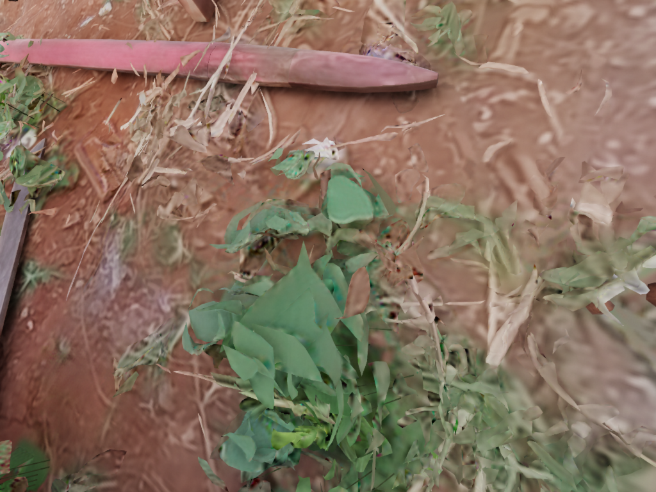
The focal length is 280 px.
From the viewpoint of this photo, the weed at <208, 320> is 0.187 m away.
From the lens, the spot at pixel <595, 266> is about 0.150 m away.
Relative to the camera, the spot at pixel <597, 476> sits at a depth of 0.150 m.
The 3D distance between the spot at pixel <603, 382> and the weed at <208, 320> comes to 0.244 m.
